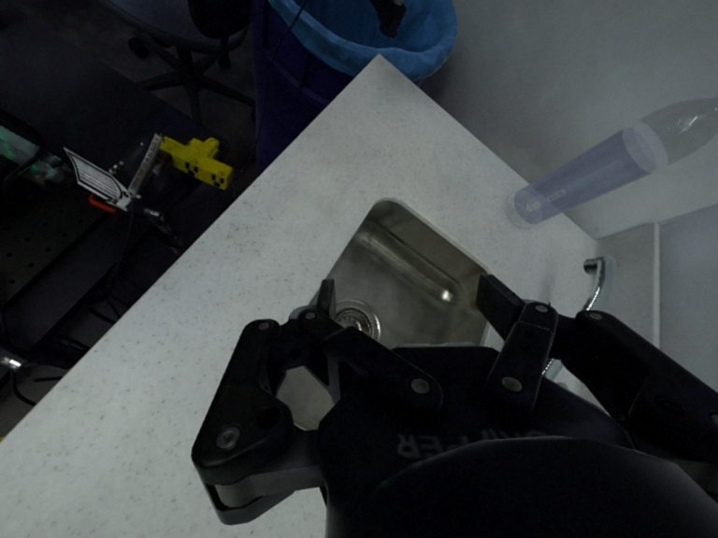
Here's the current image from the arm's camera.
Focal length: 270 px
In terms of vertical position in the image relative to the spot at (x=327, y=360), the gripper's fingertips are further up.
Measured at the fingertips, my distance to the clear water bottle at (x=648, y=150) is 0.40 m.
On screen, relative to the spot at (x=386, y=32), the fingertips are lower.
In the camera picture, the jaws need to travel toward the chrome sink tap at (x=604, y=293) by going down.
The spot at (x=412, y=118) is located 0.45 m from the end effector's fingertips.
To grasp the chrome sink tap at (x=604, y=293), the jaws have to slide right.
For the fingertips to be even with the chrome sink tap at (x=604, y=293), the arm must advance 0.13 m.
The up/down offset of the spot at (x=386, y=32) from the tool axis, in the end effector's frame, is 0.23 m up.
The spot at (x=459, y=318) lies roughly 0.41 m from the fingertips.
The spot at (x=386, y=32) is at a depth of 0.39 m.
